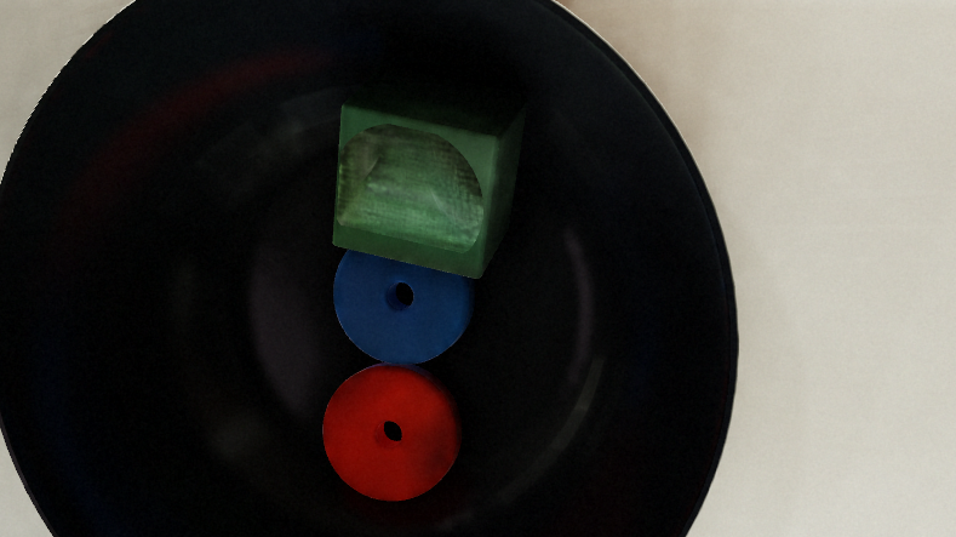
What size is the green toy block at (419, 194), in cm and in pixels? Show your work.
Physical size ≈ 4.6 cm
Edges: (405, 261), (444, 77)
Size in the image = √((444 − 405)² + (261 − 77)²) = 188 px
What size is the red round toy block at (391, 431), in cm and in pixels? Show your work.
Physical size ≈ 3.7 cm
Edges: (343, 479), (441, 382)
Size in the image = √((441 − 343)² + (479 − 382)²) = 138 px
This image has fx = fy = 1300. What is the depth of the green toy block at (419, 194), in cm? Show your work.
Depth = focal length × physical size / size in the image = 1300 × 4.6 / 188 = 31.8 cm
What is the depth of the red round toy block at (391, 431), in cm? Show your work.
Depth = focal length × physical size / size in the image = 1300 × 3.7 / 138 = 34.9 cm
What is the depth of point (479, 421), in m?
0.349
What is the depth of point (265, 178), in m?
0.344
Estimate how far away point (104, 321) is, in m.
0.333
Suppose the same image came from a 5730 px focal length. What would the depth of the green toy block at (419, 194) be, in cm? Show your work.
Depth = focal length × physical size / size in the image = 5730 × 4.6 / 188 = 140.2 cm
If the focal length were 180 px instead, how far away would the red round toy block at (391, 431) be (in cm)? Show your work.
Depth = focal length × physical size / size in the image = 180 × 3.7 / 138 = 4.8 cm
